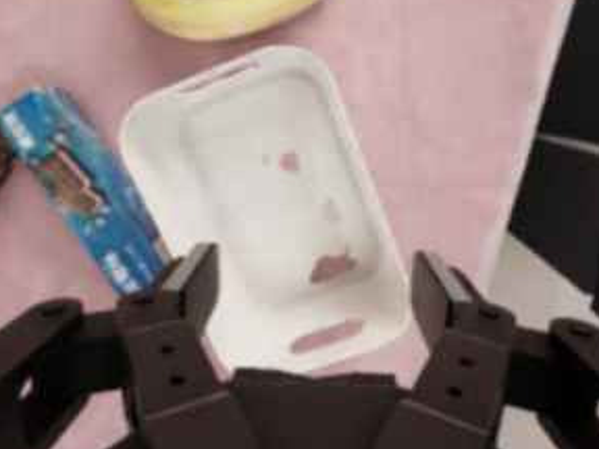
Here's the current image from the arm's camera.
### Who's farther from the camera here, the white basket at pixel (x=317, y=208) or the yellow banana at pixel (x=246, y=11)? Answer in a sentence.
The white basket, it's more distant.

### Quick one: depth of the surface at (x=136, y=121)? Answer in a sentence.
It's 31.2 cm away.

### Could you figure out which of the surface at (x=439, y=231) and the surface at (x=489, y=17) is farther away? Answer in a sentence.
The surface at (x=439, y=231) is further away.

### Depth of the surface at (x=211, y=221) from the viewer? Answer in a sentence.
I'd say 41.1 cm.

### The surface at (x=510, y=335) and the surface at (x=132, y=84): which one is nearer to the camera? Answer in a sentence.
It looks like the surface at (x=510, y=335) is nearer.

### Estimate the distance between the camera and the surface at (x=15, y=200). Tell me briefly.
44.4 cm or so.

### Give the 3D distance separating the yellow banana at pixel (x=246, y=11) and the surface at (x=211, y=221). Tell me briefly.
Around 19.1 cm, point to point.

